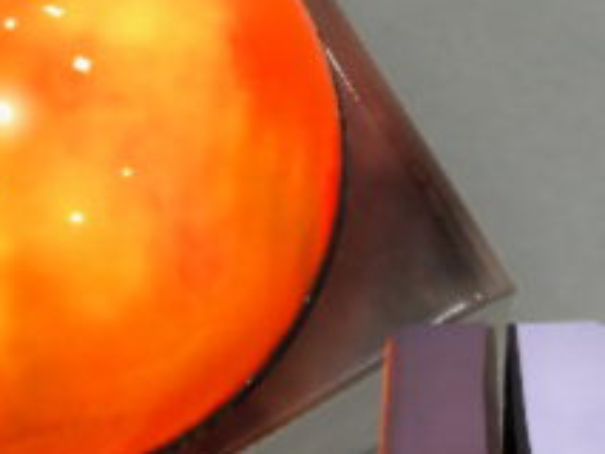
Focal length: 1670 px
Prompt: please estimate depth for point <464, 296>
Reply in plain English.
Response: Maybe 22.1 cm.

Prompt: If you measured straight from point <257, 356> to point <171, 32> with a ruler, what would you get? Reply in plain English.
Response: Looks like 4.3 cm.

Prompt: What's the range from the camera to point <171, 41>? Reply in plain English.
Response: 19.8 cm from the camera.

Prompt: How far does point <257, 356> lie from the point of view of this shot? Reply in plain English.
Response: About 21.3 cm.

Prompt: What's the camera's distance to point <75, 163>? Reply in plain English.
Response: That's 19.1 cm.

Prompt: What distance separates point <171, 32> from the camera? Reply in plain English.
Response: The camera is 19.9 cm from point <171, 32>.

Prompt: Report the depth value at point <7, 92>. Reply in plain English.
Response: Estimated at 19.0 cm.

